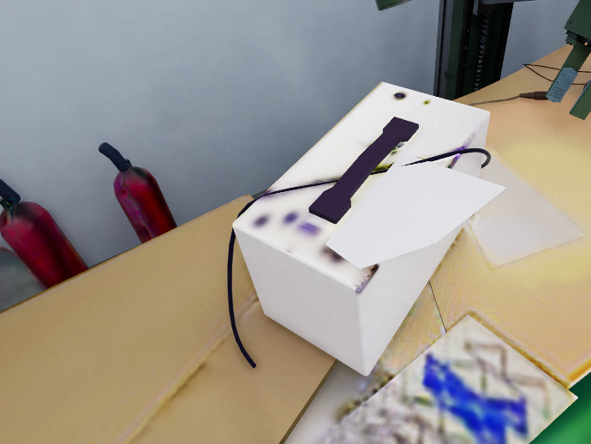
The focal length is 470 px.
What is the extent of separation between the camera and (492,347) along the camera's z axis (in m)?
0.475

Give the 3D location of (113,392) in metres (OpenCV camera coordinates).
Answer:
(-0.180, 0.170, 0.505)

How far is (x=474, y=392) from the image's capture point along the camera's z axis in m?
0.450

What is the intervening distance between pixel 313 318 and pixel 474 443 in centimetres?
18.1

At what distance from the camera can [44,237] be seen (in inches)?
55.72

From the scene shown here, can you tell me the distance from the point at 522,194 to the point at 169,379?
1.591 feet

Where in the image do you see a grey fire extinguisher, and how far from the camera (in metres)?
(3, 284), 1.362 metres

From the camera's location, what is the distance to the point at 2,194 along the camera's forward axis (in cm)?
133.2

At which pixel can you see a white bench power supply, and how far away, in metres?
[275, 261], 0.416 metres

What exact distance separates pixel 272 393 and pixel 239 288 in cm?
13.5

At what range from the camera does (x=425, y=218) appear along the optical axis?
392mm

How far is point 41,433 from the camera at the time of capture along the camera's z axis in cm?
48.9

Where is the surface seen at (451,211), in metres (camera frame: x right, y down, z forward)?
(0.136, -0.010, 0.393)

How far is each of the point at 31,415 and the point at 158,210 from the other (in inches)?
40.95

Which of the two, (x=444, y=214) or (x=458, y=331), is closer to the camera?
(x=444, y=214)

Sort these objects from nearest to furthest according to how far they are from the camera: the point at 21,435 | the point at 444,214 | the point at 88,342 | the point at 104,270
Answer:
the point at 444,214 < the point at 21,435 < the point at 88,342 < the point at 104,270

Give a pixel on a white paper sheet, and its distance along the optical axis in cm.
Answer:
(434,190), 41.1 cm

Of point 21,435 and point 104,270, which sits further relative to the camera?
point 104,270

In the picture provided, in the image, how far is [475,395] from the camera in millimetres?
447

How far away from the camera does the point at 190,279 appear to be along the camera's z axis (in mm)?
588
